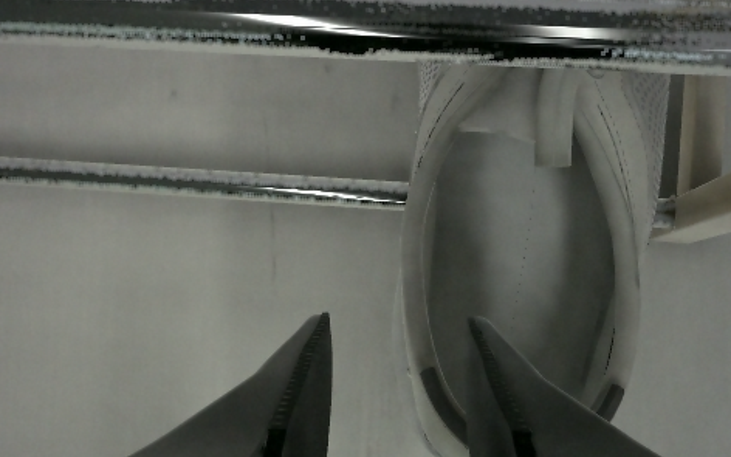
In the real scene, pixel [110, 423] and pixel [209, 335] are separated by 0.051 meters, point to point.
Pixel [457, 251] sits 0.229 meters from the camera.
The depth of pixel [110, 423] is 0.292 meters.
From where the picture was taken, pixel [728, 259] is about 0.277 meters away.
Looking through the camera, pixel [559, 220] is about 0.228 meters away.
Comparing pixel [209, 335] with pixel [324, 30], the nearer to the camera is pixel [324, 30].
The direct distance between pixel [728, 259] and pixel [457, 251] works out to 0.116 meters.
